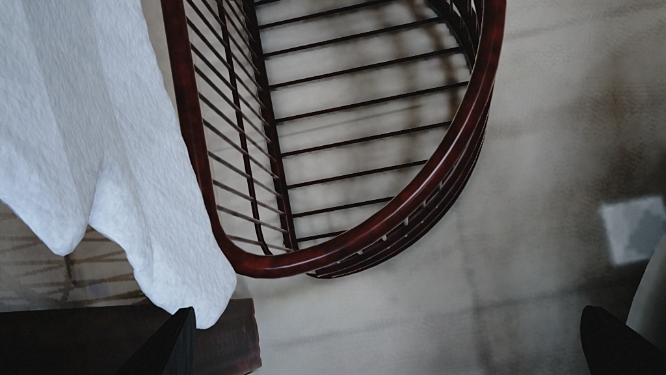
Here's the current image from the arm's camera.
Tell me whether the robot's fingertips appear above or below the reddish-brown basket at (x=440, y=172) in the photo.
below
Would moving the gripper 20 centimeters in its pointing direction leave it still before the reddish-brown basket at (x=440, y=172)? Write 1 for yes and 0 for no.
1
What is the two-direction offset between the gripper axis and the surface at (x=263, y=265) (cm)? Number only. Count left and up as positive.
5.3, -18.7
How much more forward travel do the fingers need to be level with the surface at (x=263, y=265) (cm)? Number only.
32.3
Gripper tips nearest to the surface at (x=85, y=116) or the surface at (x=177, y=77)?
surface at (x=85, y=116)
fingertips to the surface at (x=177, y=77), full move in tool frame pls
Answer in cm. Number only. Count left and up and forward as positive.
11.4, -8.5, 39.8
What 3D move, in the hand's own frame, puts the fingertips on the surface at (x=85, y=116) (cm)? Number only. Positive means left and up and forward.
11.1, -4.0, 19.7
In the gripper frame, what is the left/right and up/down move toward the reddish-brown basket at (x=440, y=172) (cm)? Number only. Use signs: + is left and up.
-6.2, -13.4
